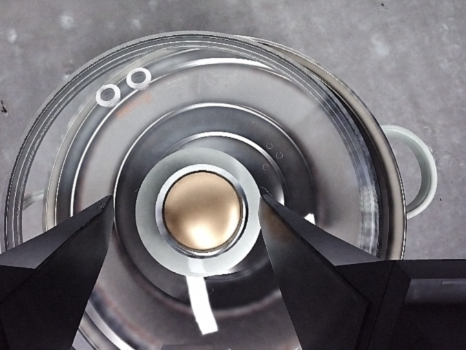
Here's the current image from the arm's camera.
forward reach from the jaw tips to the surface at x=246, y=19:
11 in.
the surface at x=447, y=200 horizontal offset from tool tip:
Right: 11 in.
the surface at x=447, y=200 depth estimate:
14 in.
TCP approach distance the surface at x=3, y=161:
8 in.
left or right from the fingertips to the surface at x=3, y=161:
Left.
the surface at x=246, y=19 vertical alignment error from the gripper axis, hand camera:
Up: 3 in.
